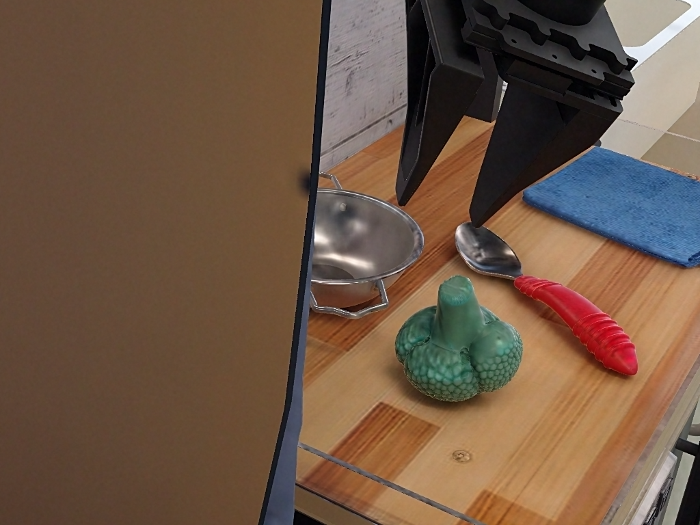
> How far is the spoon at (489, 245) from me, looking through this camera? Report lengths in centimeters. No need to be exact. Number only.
60
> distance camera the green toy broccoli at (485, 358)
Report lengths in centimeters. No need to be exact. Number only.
46
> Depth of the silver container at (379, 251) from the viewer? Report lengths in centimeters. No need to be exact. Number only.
57
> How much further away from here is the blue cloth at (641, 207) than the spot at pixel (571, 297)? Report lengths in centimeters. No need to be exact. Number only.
12
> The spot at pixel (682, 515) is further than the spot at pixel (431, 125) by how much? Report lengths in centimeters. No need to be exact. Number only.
28
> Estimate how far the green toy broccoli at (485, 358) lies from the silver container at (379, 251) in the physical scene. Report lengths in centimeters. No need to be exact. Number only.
13
